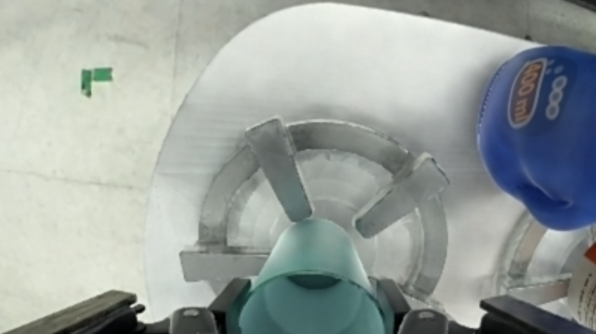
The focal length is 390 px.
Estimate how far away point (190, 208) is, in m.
0.204
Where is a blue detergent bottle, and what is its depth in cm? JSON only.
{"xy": [559, 105], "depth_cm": 11.9}
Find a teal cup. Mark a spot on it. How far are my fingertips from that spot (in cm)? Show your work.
Where the fingertips would meet: at (312, 302), depth ≈ 14.3 cm
Teal cup: at (312, 310), depth ≈ 16.8 cm
Ahead = object depth - fingertip depth = 16.8 - 14.3 = 2.5 cm
Right of the fingertips ≈ -0.1 cm
Down from the fingertips ≈ 1.3 cm
Straight-line distance = √(ahead² + right² + down²) = √(2.5² + (-0.1)² + 1.3²) = 2.8 cm
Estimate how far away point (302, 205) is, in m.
0.178
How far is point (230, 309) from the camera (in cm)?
11.0
